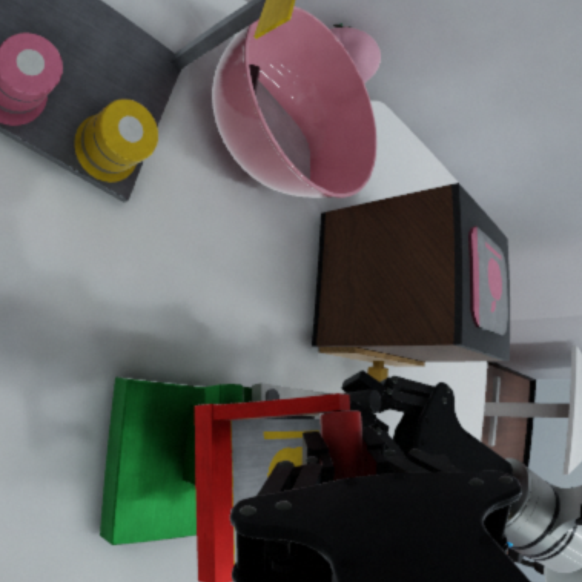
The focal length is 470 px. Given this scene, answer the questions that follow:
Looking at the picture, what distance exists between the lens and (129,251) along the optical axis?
10.73 inches

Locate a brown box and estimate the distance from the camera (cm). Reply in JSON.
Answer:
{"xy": [404, 255], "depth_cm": 35.4}

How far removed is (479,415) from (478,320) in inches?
19.12

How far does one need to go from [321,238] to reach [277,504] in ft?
1.02

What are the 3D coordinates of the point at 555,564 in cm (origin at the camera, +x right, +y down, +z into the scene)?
(22.2, 22.0, 29.8)

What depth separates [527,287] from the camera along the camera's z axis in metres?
1.26

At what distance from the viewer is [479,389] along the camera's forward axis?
74.1cm

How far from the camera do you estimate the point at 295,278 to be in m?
0.39

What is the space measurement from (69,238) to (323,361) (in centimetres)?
24.5

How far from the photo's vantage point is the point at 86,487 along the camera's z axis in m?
0.24

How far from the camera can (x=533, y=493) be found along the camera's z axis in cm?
27.7

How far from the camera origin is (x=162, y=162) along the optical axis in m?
0.29

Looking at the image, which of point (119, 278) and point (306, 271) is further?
point (306, 271)

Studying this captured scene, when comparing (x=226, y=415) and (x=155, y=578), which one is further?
(x=155, y=578)

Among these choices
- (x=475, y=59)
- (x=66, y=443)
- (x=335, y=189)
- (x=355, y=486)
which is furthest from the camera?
(x=475, y=59)

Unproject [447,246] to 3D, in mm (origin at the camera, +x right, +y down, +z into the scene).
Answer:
(115, -32, 331)

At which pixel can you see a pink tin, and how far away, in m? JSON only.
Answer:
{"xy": [6, 74], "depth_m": 0.182}

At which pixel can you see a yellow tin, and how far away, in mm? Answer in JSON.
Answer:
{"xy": [129, 143], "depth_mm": 237}

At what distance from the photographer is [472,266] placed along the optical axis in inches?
13.05

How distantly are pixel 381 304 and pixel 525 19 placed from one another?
326 millimetres
